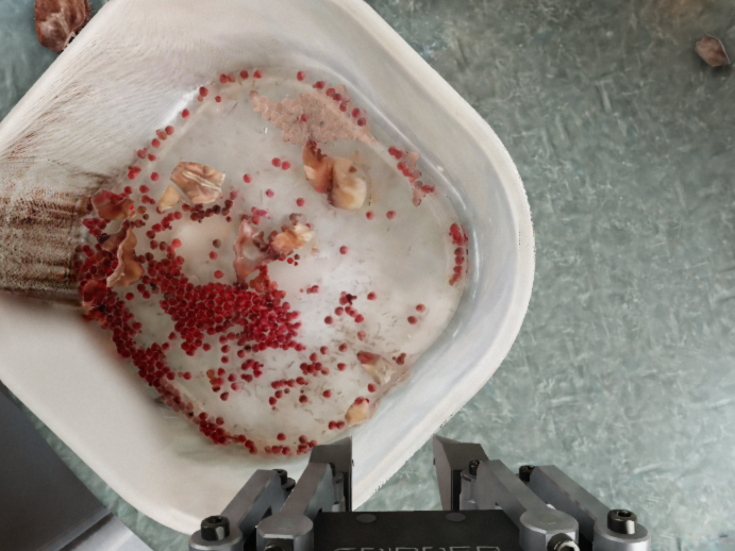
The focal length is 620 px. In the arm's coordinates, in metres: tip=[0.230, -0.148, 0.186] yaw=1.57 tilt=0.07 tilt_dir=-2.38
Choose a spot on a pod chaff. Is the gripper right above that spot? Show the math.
Pod chaff: pixel (133, 268)
Going straight down, the gripper lands at: (391, 396)
Gap right in the picture ~ -0.132 m
Gap up in the picture ~ 0.068 m
Picture right, in the arm's axes = (cos(yaw), sin(yaw)) = (cos(1.57), sin(1.57)) = (0.001, 1.000)
Picture up, in the arm's axes = (-sin(yaw), cos(yaw)) = (-1.000, 0.001)
Move = gap right * picture right + gap up * picture up = -0.132 * (0.001, 1.000) + 0.068 * (-1.000, 0.001) = (-0.068, -0.132) m
New position = tip + move = (0.230, -0.148) + (-0.068, -0.132) = (0.162, -0.280) m
Length of the move = sqrt((-0.068)**2 + (-0.132)**2) = 0.148 m
Lined up (within 0.02 m)? 0.148 >= 0.02, so no
